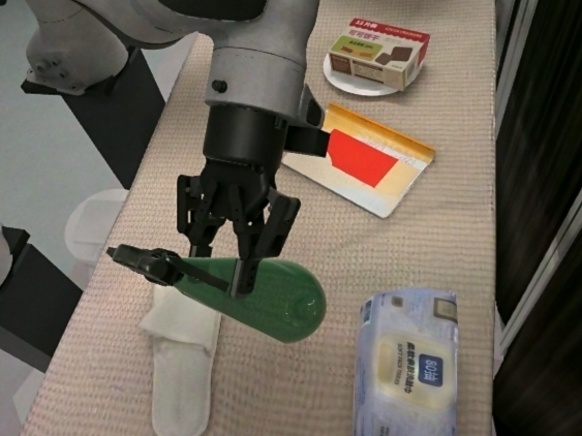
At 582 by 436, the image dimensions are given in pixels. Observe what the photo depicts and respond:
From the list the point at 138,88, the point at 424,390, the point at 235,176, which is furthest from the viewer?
the point at 138,88

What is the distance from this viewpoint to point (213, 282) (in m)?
0.398

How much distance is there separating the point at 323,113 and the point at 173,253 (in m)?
0.216

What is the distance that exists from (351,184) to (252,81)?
40.6 centimetres

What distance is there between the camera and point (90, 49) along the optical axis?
3.261ft

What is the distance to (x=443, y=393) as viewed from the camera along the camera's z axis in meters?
0.540

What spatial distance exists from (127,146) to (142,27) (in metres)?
0.771

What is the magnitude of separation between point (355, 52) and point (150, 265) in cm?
67.6

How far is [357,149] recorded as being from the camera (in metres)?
0.857

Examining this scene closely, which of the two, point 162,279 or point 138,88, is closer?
point 162,279

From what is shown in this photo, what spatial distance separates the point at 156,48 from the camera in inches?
20.50

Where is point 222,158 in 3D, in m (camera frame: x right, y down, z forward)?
(-0.060, -0.053, 0.455)

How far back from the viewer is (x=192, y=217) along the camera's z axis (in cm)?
52.8

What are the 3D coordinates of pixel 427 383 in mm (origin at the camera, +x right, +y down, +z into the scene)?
(145, 177, 549)

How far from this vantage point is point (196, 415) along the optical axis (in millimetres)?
650

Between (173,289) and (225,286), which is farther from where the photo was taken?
(173,289)

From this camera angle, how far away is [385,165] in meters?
0.831
